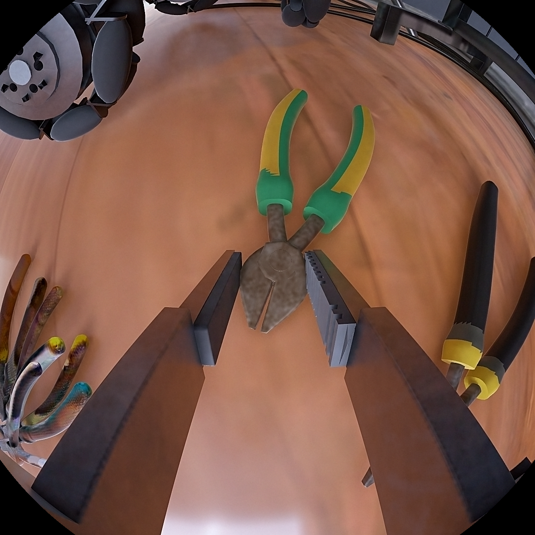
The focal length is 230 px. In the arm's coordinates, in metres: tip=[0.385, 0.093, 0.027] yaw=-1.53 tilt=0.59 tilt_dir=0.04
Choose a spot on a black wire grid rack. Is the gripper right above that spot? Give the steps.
Black wire grid rack: at (383, 38)
Spot straight below the gripper: (273, 266)
Error right in the picture: about 0.166 m
Error up in the picture: about 0.344 m
Picture right, in the arm's axes = (cos(yaw), sin(yaw)) = (cos(-1.53), sin(-1.53)) = (0.041, -0.999)
Picture up, in the arm's axes = (-sin(yaw), cos(yaw)) = (0.999, 0.041)
Move = error right * picture right + error up * picture up = 0.166 * (0.041, -0.999) + 0.344 * (0.999, 0.041) = (0.350, -0.152) m
New position = tip + move = (0.385, 0.093) + (0.350, -0.152) = (0.735, -0.059) m
Length of the move = sqrt(0.350^2 + (-0.152)^2) = 0.382 m
Lined up (within 0.02 m)? 0.382 >= 0.02, so no
